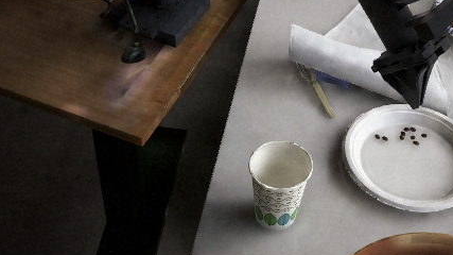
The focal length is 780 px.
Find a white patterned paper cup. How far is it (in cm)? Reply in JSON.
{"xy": [276, 175], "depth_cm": 114.2}
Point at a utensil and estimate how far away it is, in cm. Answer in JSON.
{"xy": [309, 77], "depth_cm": 135.7}
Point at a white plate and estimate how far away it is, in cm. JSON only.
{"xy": [436, 176], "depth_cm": 122.7}
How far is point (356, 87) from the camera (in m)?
1.36
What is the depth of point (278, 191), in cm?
104.9
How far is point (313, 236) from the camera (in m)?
1.13
